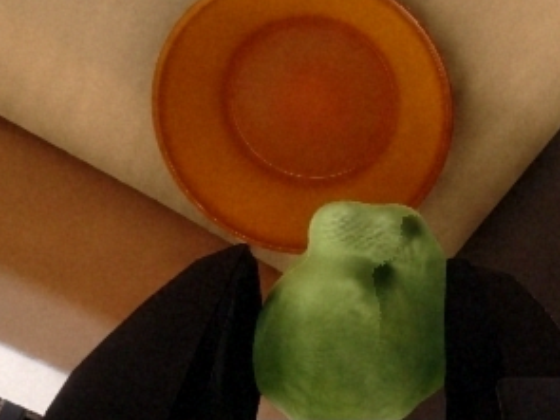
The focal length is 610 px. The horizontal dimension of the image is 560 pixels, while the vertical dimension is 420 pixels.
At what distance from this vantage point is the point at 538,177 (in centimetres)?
17.6

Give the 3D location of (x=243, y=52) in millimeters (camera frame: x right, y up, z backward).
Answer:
(-9, 46, -185)

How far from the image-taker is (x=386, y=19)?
0.159 m

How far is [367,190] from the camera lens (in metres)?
0.186

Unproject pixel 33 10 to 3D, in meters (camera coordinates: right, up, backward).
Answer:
(-0.068, 0.057, -0.193)

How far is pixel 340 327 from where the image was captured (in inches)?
3.39

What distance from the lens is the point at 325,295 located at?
8.9 centimetres

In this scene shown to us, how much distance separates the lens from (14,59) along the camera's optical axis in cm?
20.0

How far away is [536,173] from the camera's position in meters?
0.178

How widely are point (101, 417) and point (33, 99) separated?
157 mm

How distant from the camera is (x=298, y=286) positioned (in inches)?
3.60
